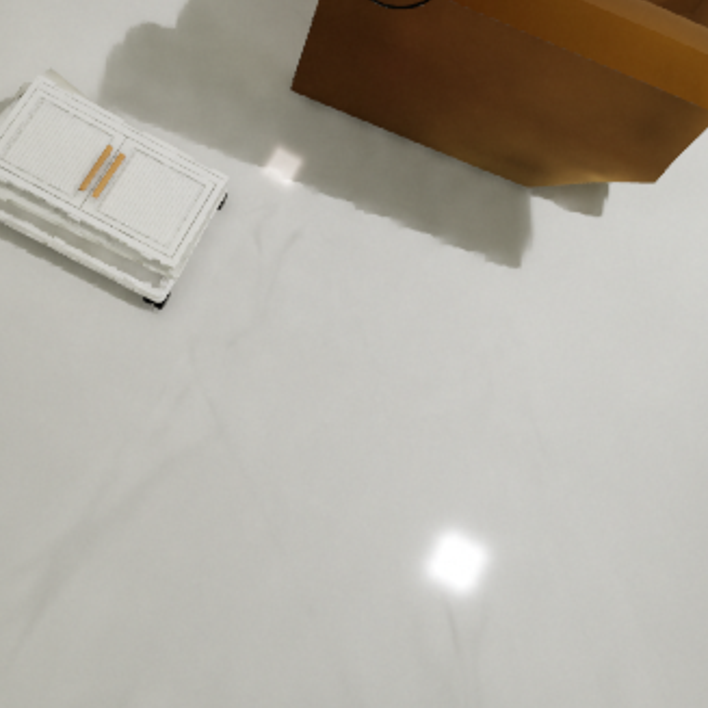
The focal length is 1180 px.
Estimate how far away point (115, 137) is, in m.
1.99
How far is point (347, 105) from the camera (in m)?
2.23
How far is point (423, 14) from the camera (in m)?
1.95
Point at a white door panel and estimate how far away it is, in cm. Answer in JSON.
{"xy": [70, 154], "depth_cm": 195.5}
